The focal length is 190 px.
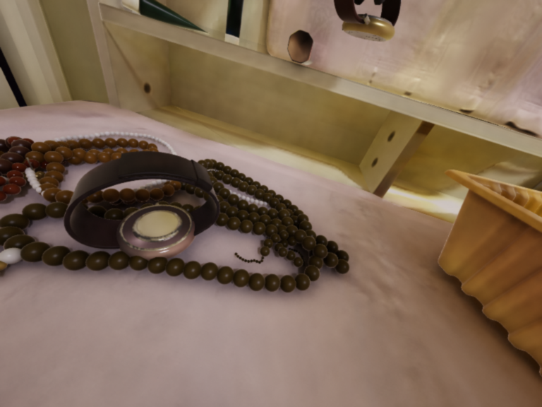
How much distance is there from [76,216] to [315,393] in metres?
0.116

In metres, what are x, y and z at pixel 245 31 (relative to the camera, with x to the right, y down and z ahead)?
(-0.033, -0.217, 0.241)

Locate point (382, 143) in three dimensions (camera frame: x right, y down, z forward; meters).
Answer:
(0.144, -0.078, 0.247)

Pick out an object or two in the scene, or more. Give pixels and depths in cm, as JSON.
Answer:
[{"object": "dark bead necklace", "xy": [313, 243], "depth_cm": 11.1}, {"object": "watch", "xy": [362, 22], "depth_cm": 10.9}, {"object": "brown bead necklace", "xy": [73, 148], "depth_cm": 13.7}]

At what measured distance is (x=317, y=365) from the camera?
7.7cm

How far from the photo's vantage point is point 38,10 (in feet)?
0.809

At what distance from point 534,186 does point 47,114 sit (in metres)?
0.585

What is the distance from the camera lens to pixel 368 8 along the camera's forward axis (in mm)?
198

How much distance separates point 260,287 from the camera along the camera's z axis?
92 mm

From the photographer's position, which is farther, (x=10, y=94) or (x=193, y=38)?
(x=10, y=94)

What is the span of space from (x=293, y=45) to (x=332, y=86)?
0.155 ft

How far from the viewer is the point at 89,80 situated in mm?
327

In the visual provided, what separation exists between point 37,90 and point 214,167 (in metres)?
0.379

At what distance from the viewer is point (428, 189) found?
294 mm

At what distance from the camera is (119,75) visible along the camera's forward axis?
0.214 metres

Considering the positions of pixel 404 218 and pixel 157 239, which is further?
pixel 404 218

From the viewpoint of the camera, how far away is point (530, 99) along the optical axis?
0.685 ft

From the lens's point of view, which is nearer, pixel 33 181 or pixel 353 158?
pixel 33 181
